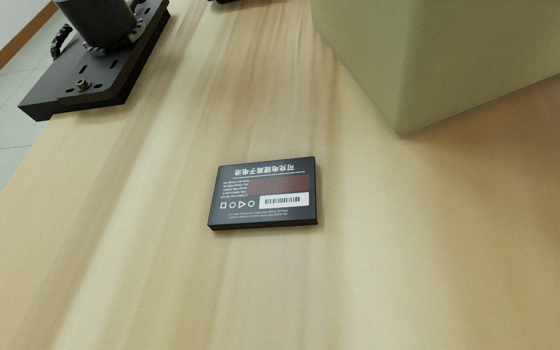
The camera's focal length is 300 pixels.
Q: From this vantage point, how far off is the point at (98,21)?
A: 306 millimetres
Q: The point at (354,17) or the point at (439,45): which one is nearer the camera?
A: the point at (439,45)
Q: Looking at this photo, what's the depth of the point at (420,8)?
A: 136 millimetres
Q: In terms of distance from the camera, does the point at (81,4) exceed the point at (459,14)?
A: yes
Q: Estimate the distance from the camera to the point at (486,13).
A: 149 millimetres
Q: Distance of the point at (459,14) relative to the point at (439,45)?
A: 16 millimetres
